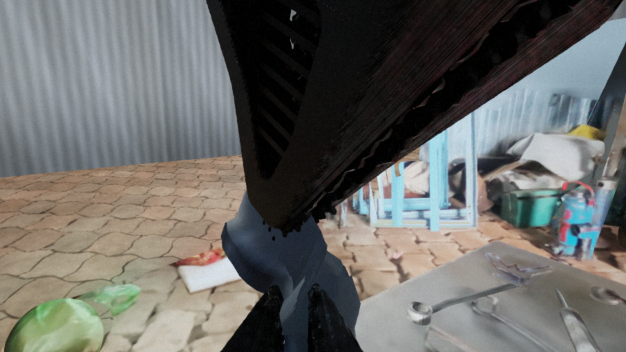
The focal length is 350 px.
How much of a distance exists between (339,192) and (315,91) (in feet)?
0.126

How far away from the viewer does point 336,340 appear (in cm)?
6.4

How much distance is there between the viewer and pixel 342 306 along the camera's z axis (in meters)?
0.093

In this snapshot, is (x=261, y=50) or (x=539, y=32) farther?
(x=261, y=50)

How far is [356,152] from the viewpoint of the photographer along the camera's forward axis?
62 mm

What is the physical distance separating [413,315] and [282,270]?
1.250 feet

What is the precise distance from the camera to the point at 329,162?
0.061m

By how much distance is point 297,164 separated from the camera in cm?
6.9

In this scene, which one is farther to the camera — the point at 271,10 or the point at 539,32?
the point at 271,10

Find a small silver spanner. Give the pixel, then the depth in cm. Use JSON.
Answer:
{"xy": [423, 310], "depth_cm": 43.3}

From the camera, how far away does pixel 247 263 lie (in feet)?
0.304

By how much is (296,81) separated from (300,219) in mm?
33

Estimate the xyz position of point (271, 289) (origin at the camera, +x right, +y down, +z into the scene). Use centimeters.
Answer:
(-1.0, 2.6, 8.0)

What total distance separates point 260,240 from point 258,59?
0.158 feet

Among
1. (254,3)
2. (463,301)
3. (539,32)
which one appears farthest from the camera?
(463,301)

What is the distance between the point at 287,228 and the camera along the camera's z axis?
0.089m

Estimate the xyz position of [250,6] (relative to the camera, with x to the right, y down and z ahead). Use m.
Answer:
(-0.013, -0.036, 0.073)

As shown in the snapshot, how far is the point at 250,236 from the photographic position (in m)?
0.099
